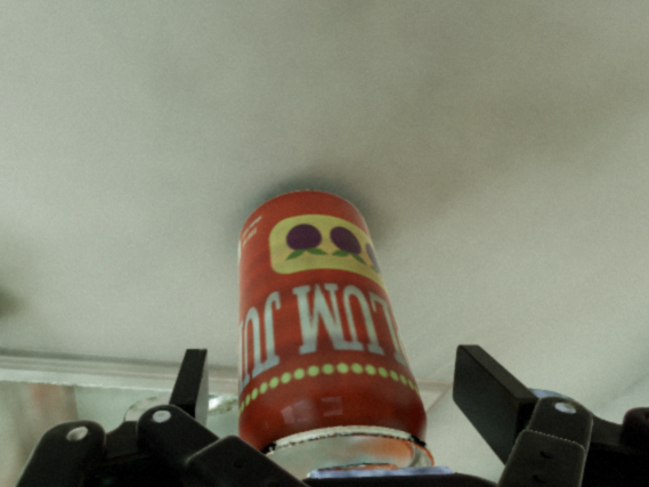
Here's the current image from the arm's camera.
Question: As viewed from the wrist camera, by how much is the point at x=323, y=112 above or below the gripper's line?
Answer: 8.7 cm up

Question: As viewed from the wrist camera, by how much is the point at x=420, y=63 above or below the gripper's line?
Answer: 10.3 cm up

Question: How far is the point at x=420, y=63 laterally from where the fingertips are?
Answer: 3.1 cm right

